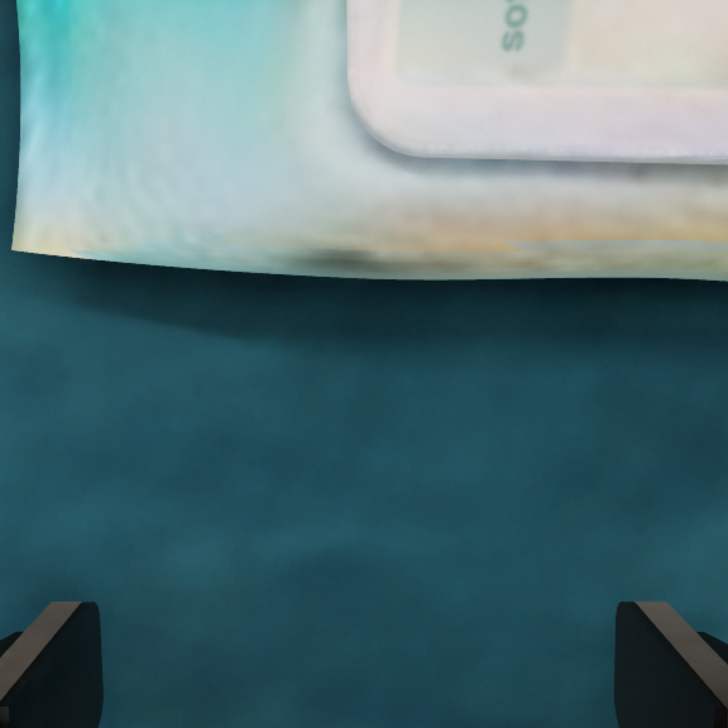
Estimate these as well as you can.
gripper-frame offset to the spot at [554, 518]?
A) right 0.04m, up 0.01m, forward 0.03m
B) left 0.04m, up 0.01m, forward 0.03m
Answer: A)
State whether the spot at [255, 698] appears left or right of the gripper.
A) right
B) left
Answer: B)
Say the move that gets the fingers lined up with the spot at [62, 526].
A) left 0.06m, up 0.01m
B) right 0.06m, up 0.01m
Answer: A)
